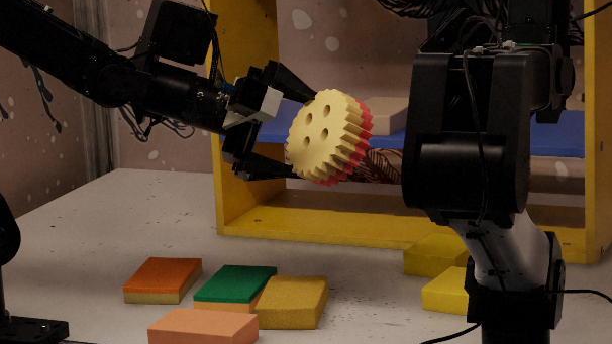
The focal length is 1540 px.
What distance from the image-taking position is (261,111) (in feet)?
5.278

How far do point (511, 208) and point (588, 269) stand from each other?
696 millimetres

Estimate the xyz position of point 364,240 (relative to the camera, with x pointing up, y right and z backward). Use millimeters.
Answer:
(-88, 75, -1985)

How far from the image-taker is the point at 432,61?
122.2 centimetres

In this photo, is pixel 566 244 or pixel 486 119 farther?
pixel 566 244

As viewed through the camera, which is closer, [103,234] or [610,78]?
[610,78]

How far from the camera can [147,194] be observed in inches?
90.57

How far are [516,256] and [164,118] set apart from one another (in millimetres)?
541

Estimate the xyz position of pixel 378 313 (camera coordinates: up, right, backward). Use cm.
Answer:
(-16.0, 8.2, -174.8)

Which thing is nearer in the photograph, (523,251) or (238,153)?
(523,251)

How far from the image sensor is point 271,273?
183.8 centimetres

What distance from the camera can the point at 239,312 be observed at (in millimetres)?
1763

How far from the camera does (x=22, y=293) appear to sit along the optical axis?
188.3 centimetres

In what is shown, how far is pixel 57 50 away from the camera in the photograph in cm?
163.4

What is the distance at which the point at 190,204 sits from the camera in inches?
87.92

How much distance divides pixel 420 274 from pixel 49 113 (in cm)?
78.6

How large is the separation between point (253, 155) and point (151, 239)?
1.441ft
